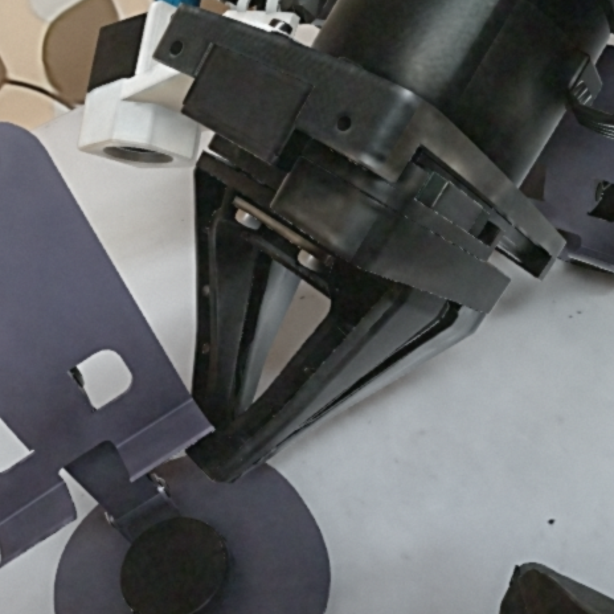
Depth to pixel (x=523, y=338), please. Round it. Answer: roughly 21 centimetres
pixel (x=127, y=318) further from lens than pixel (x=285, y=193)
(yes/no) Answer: yes
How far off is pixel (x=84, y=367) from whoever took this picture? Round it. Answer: roughly 25 centimetres
